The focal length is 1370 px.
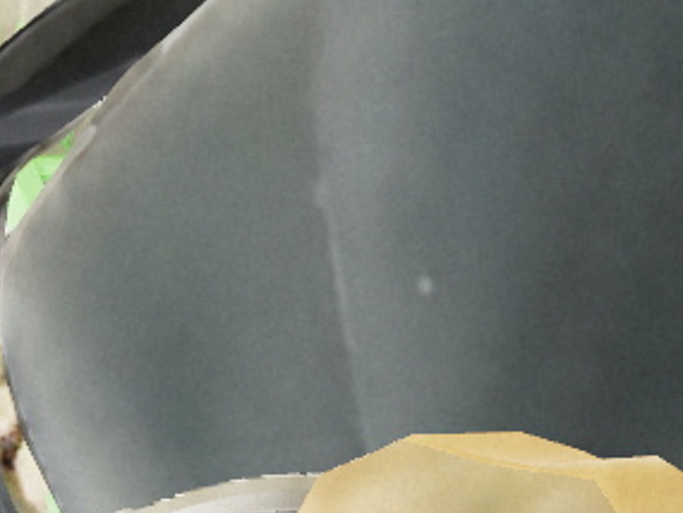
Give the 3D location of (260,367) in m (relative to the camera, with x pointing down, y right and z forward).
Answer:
(0.032, -0.023, 0.395)

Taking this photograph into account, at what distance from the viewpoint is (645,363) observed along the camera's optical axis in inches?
10.36

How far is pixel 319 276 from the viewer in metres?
0.36

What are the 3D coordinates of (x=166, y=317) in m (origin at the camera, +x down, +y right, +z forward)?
(0.020, -0.056, 0.443)

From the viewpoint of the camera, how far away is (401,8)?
0.30 m

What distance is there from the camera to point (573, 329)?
271 mm

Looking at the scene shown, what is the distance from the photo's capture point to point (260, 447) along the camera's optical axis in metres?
0.40

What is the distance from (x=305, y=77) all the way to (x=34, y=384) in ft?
0.81

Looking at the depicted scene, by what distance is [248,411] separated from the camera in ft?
1.32

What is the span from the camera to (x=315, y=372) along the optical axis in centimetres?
36.4

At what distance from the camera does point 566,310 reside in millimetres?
271

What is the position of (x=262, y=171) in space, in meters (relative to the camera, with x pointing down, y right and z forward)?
(-0.023, -0.021, 0.379)

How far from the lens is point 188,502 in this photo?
0.18 metres
